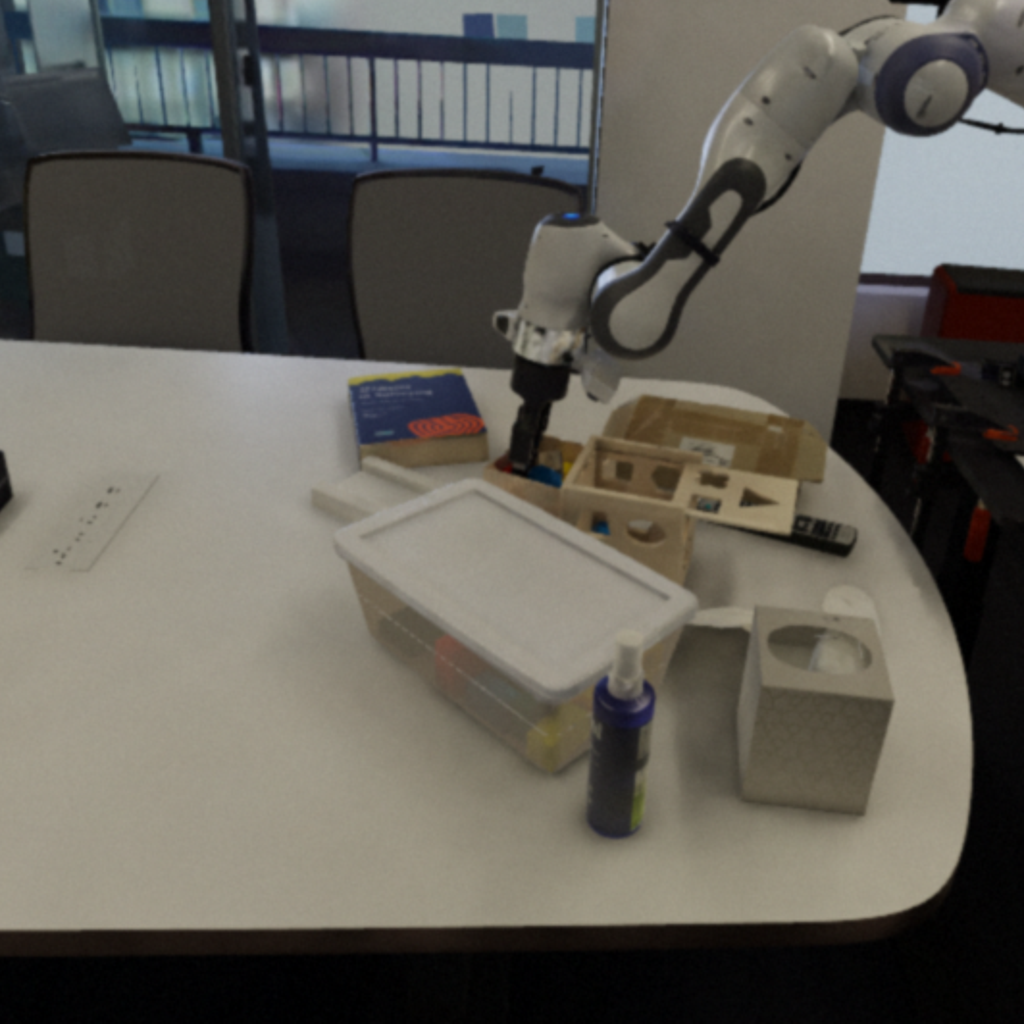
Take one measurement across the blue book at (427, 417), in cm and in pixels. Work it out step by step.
Real size: about 18.6 cm
Endpoints: (352, 424), (480, 413)
Size in pixels = sqrt((480 - 352)^2 + (424 - 413)^2) = 128 px
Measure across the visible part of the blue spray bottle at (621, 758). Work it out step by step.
Real size: about 4.8 cm
Endpoints: (589, 755), (648, 761)
Size in pixels = sqrt((648 - 589)^2 + (761 - 755)^2) = 59 px
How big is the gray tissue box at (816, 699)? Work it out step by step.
Real size: about 17.2 cm
Endpoints: (803, 808), (827, 612)
Size in pixels = sqrt((827 - 803)^2 + (808 - 612)^2) = 197 px
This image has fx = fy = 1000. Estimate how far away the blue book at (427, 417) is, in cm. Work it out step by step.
Depth = focal length * real size / size in pixels = 1000 * 18.6 / 128 = 145.3 cm
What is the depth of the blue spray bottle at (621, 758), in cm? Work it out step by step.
Depth = focal length * real size / size in pixels = 1000 * 4.8 / 59 = 81.4 cm
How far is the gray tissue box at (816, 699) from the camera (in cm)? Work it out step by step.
Depth = focal length * real size / size in pixels = 1000 * 17.2 / 197 = 87.3 cm
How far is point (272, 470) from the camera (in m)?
1.39
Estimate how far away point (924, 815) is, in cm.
88.4
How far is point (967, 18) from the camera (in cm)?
107.5
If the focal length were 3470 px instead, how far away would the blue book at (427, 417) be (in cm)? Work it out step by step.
Depth = focal length * real size / size in pixels = 3470 * 18.6 / 128 = 504.2 cm
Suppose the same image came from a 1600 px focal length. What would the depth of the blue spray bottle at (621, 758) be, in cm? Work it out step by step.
Depth = focal length * real size / size in pixels = 1600 * 4.8 / 59 = 130.2 cm
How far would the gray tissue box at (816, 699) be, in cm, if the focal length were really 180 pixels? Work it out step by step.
Depth = focal length * real size / size in pixels = 180 * 17.2 / 197 = 15.7 cm
